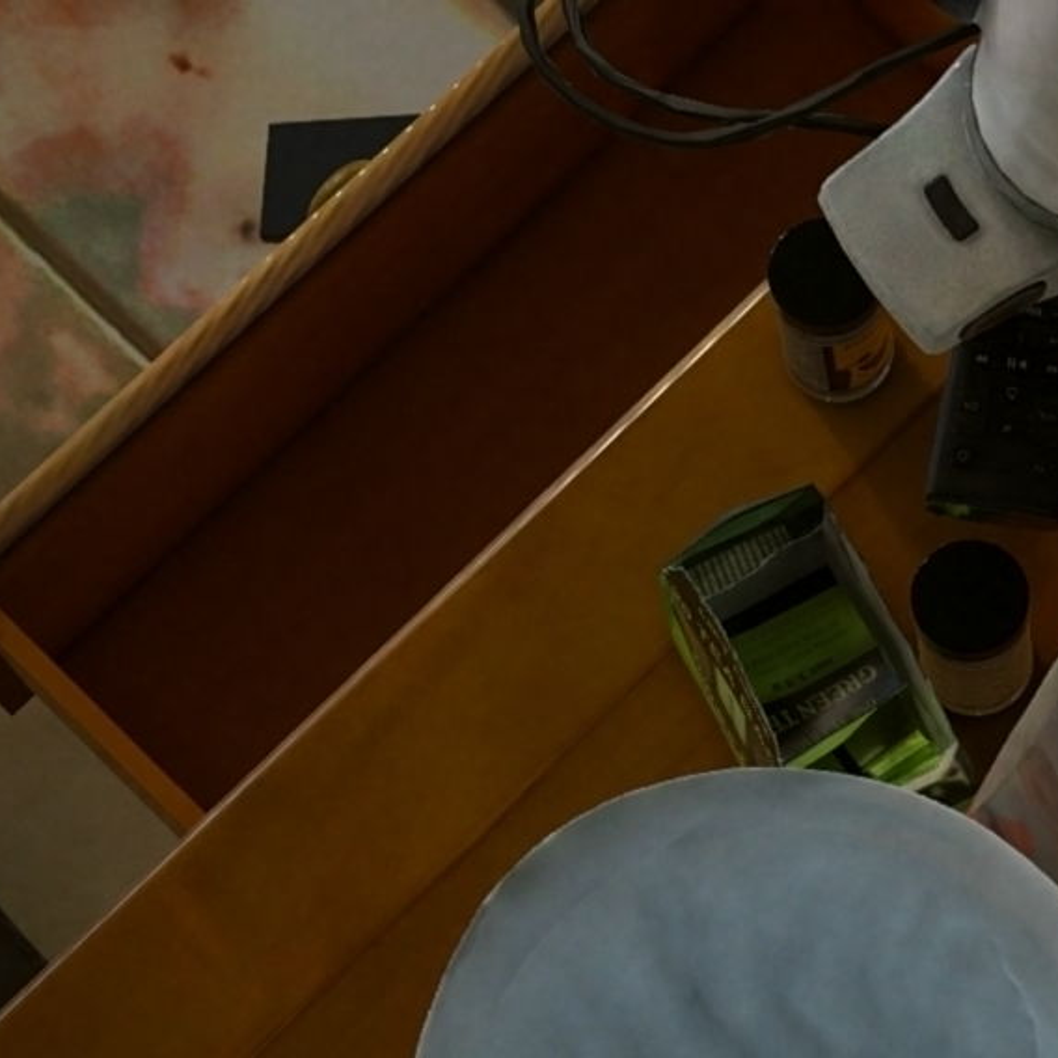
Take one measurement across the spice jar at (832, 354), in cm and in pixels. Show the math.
Physical size ≈ 4.5 cm
Endpoints: (784, 357), (893, 351)
Size in the image = √((893 − 784)² + (357 − 351)²) = 109 px
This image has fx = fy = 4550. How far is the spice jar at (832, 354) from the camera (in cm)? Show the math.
Distance = focal length × physical size ÷ size in the image = 4550 × 4.5 ÷ 109 = 187.8 cm
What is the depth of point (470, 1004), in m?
1.42
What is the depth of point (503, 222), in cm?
208.4
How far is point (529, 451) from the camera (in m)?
2.07
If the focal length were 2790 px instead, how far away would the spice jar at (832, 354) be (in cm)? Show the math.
Distance = focal length × physical size ÷ size in the image = 2790 × 4.5 ÷ 109 = 115.2 cm
